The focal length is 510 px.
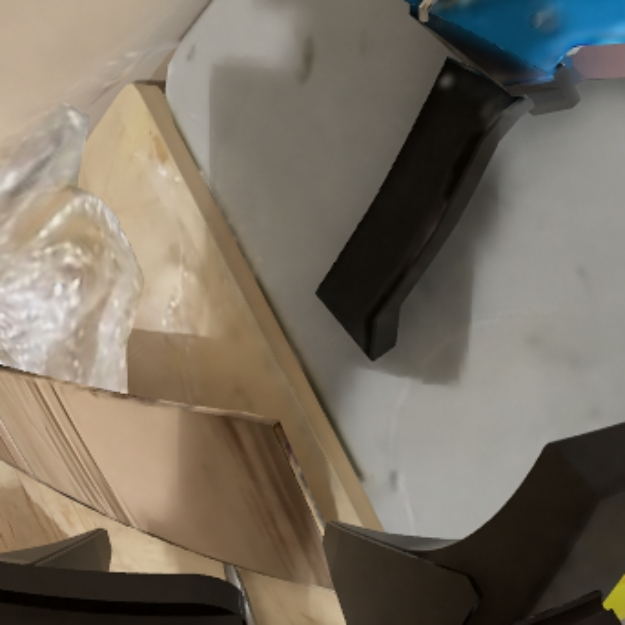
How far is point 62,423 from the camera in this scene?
307mm

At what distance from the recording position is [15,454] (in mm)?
410

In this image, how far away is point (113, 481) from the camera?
0.311 meters

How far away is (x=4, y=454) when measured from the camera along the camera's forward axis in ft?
1.425

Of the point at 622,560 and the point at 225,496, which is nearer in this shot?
the point at 622,560

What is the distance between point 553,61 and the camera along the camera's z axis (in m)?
0.113

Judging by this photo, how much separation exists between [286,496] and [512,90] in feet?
0.613

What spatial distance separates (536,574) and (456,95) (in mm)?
137

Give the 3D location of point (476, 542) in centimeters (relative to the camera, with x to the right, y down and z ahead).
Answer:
(2.6, 3.6, 7.1)

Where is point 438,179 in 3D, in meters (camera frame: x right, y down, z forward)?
(0.042, -0.042, 0.159)

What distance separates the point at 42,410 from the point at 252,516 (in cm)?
17.3

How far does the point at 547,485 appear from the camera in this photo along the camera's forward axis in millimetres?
56

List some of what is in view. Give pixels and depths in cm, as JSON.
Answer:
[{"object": "flat cardboard sheet", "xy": [246, 518], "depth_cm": 25.1}]

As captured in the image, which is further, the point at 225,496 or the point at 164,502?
the point at 164,502

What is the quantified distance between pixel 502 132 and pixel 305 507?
0.173m

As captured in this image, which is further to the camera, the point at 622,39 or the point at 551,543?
the point at 622,39

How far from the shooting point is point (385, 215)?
6.84 inches

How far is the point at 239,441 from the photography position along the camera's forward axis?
219mm
